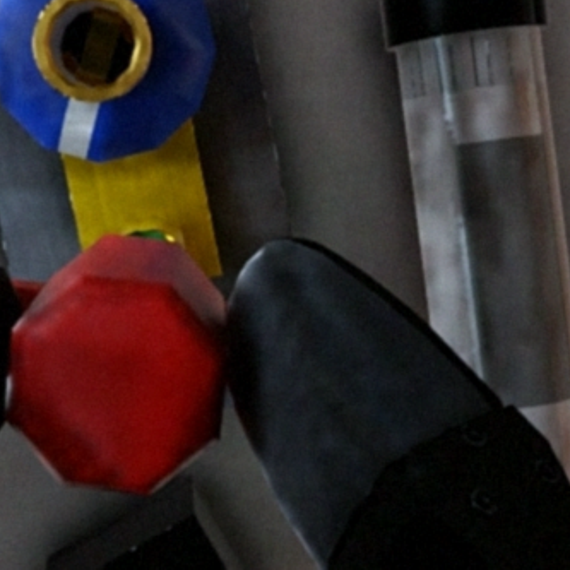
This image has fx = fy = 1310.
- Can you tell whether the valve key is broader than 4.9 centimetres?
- No
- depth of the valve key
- Roughly 13.0 centimetres
